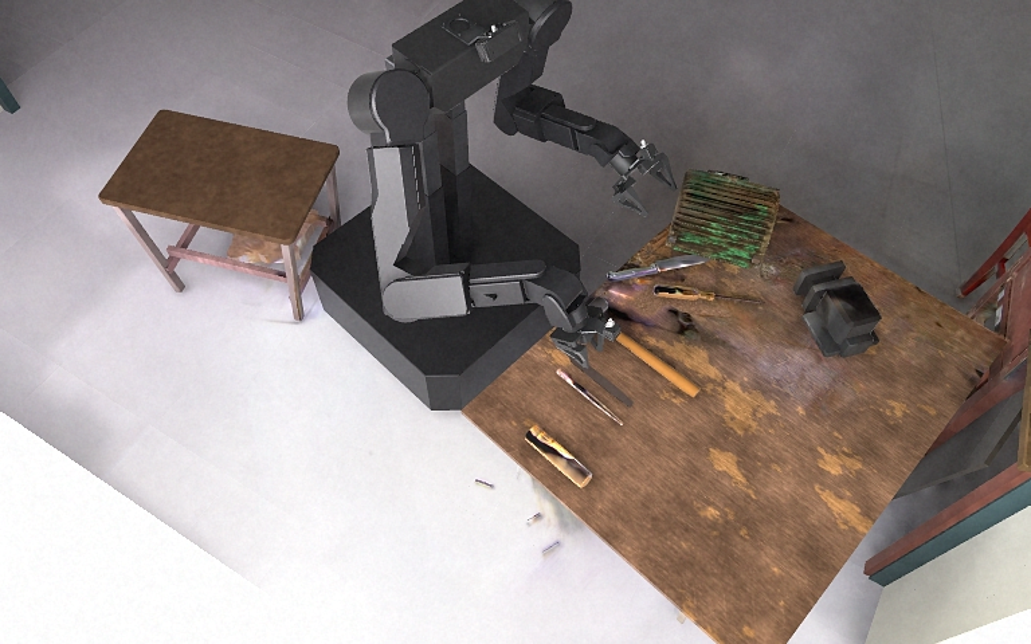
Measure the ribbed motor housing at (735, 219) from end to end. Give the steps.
Physical size ≈ 20.8 cm
Endpoints: (676, 204), (773, 229)
Apparent size = √((773 - 676)² + (229 - 204)²) = 100 px
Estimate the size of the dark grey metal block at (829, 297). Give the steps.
Physical size ≈ 20.7 cm
Endpoints: (812, 267), (862, 352)
Apparent size = √((862 - 812)² + (352 - 267)²) = 99 px
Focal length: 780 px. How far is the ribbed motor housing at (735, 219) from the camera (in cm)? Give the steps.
Distance from the camera = focal length · physical size / apparent size = 780 · 20.8 / 100 = 162.2 cm
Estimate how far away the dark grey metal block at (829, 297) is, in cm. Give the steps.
Distance from the camera = focal length · physical size / apparent size = 780 · 20.7 / 99 = 163.1 cm
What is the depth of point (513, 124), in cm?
191.5
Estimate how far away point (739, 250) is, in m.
1.679
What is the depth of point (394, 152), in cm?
143.3
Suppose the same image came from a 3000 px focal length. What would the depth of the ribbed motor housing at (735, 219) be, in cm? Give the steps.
Distance from the camera = focal length · physical size / apparent size = 3000 · 20.8 / 100 = 624.0 cm
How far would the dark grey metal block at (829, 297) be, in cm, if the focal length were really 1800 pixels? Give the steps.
Distance from the camera = focal length · physical size / apparent size = 1800 · 20.7 / 99 = 376.4 cm
